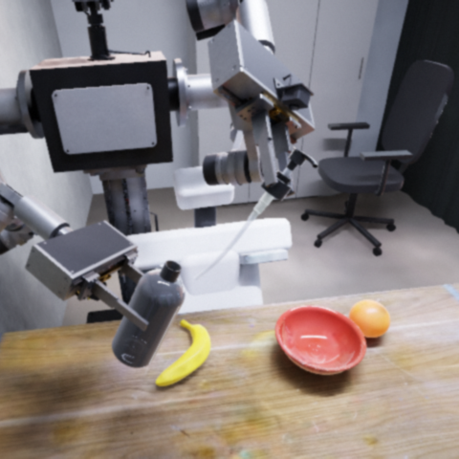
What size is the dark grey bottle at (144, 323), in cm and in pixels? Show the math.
Physical size ≈ 17.0 cm
Endpoints: (124, 364), (175, 262)
Size in pixels = √((175 − 124)² + (364 − 262)²) = 114 px
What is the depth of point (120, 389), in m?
0.701
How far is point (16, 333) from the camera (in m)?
0.837
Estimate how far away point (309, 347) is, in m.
0.757
